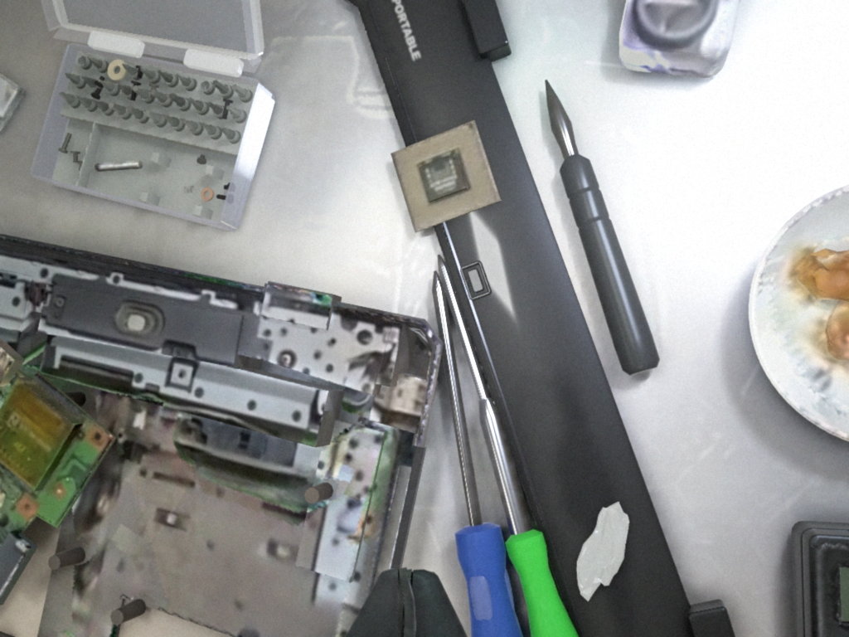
Should the TCP slide left or right to align with the beige cpu chip?

right

How far must the end effector move forward until its tips are level with the green screwdriver seen at (x=527, y=552)?

13.9 centimetres

gripper axis vs the surface at (x=568, y=153): inside 4 centimetres? True or false?

false

Let me know the depth of the beige cpu chip.

29.1 centimetres

The green screwdriver seen at (x=527, y=552), left or right of the fingertips, and how much?

4.2 centimetres to the right

how far is the surface at (x=568, y=153) in front of gripper along the direction its pointing

20.8 centimetres

By how much, and which way, is the surface at (x=642, y=319) off to the side of the gripper?

8.3 centimetres to the right

Gripper-frame vertical error to the beige cpu chip?

0.4 centimetres up

